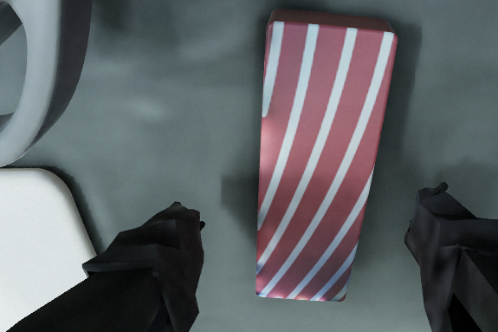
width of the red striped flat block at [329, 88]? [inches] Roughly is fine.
Around 1 in across.
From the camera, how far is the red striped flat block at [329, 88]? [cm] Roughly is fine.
9 cm.
